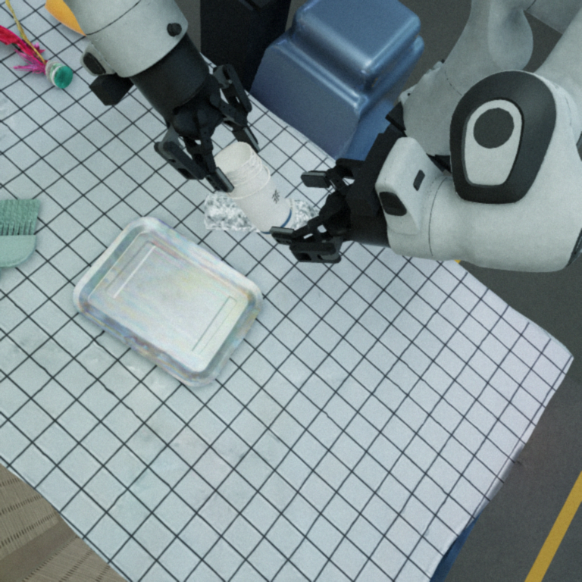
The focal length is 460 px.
[request] For this image, determine the depth of the spot at pixel 197,63. Measure in meters. Just the number.
[reply] 0.467
[request] Check whether the distance from the camera to the colourful feather shuttlecock located at 57,72 exceeds 2 metres. (yes/no)
[reply] no
[request] i need the depth for the silver metal tray located at 145,294
Measure in meters. Just the number.
[reply] 0.720
[request] Guess how far the green hand brush located at 23,245 is from the lens. Measure in meters. Just the number.
[reply] 0.701
